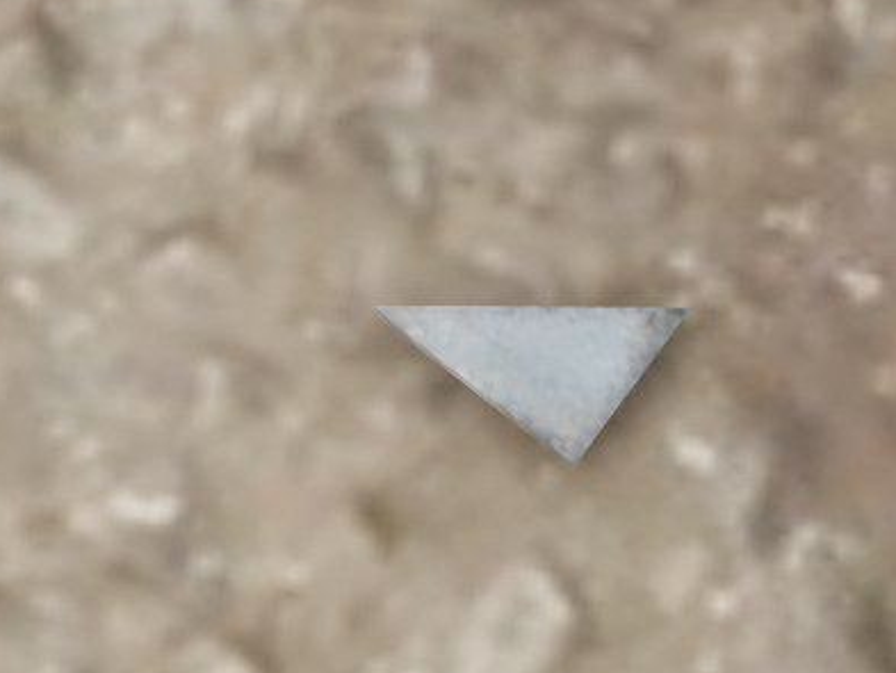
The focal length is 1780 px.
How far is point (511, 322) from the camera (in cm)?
15.1
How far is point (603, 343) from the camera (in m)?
0.151
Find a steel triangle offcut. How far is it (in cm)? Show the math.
Location: (577, 361)
Endpoints: (529, 435), (531, 306)
Size in pixels = √((531 − 529)² + (435 − 306)²) = 129 px
Actual size ≈ 1.1 cm
Depth = focal length × actual size ÷ size in pixels = 1780 × 1.1 ÷ 129 = 15.2 cm
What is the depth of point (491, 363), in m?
0.151
